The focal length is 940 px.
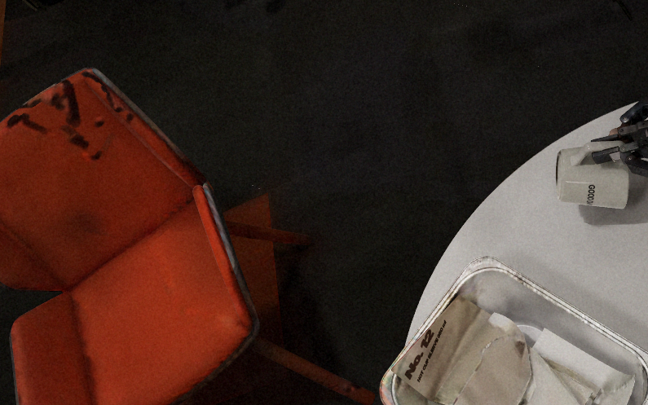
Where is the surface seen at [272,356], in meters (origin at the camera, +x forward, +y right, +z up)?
(2.118, -0.116, -0.348)

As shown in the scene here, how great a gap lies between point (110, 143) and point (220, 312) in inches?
19.12

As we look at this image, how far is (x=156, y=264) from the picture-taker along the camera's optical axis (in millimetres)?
2217

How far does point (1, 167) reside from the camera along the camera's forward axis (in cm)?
216.1

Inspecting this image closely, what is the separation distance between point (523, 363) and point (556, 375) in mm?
51

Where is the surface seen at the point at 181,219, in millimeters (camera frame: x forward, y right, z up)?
(2268, -345, -41)

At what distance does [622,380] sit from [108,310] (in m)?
1.359

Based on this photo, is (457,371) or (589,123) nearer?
(457,371)

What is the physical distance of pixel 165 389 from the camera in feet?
6.672

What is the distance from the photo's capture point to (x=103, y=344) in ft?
7.095

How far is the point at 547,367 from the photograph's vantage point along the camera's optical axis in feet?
4.113

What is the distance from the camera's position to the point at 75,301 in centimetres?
232.3

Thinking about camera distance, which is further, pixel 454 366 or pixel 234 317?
pixel 234 317

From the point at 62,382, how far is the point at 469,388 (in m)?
1.143

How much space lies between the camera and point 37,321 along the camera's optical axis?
7.236 ft

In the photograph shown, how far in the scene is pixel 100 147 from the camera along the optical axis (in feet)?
7.159

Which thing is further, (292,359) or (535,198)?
(292,359)
